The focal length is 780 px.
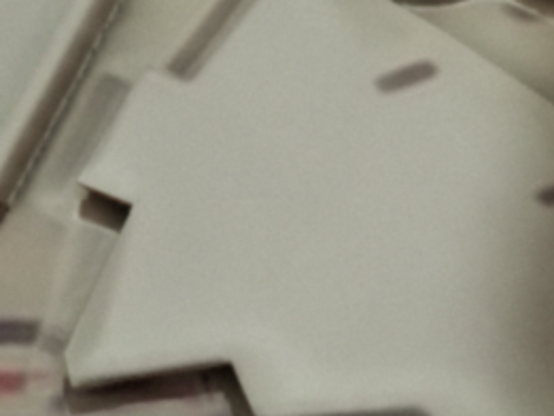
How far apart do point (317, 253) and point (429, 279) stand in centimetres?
2.7

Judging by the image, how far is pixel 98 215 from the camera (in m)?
0.204

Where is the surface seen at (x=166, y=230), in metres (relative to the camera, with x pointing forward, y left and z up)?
(0.190, 0.026, -0.006)

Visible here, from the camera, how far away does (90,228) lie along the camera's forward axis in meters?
0.204

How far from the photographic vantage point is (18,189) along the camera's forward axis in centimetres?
20.9

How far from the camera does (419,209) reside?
18.0cm

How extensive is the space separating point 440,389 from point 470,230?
0.037 m

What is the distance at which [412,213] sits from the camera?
18.0 centimetres

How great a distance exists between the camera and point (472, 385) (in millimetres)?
170

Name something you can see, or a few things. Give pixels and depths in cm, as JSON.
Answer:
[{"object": "flat fir tree cast", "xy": [448, 189], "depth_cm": 18.0}]

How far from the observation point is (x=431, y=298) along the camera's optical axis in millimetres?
175

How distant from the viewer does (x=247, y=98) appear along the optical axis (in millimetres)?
193

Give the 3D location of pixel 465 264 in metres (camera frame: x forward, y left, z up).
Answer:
(0.176, -0.043, -0.013)
